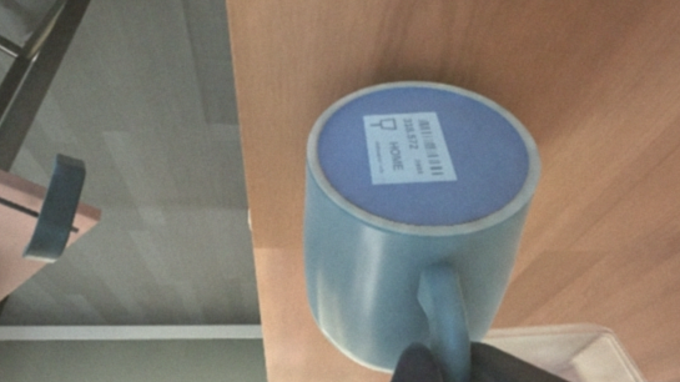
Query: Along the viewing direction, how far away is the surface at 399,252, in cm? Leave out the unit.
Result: 12.6
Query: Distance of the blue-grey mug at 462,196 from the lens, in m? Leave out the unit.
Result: 0.131
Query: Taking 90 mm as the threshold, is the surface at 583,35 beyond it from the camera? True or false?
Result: True
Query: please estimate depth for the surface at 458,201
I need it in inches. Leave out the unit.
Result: 5.1
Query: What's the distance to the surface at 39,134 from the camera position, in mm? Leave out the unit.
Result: 1436
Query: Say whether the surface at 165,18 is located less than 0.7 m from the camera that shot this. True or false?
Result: False
